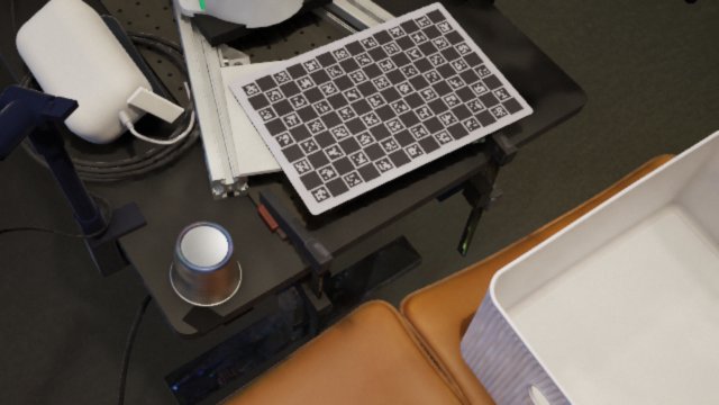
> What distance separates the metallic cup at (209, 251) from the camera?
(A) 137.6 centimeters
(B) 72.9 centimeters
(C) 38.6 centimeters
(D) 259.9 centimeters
B
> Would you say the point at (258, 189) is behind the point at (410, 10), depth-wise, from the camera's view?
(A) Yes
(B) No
B
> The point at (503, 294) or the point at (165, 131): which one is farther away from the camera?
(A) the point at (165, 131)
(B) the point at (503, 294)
A
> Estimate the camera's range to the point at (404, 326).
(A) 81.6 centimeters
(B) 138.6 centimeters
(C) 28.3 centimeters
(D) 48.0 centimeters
A
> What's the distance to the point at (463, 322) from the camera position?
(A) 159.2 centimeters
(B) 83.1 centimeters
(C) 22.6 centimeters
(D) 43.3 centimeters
B
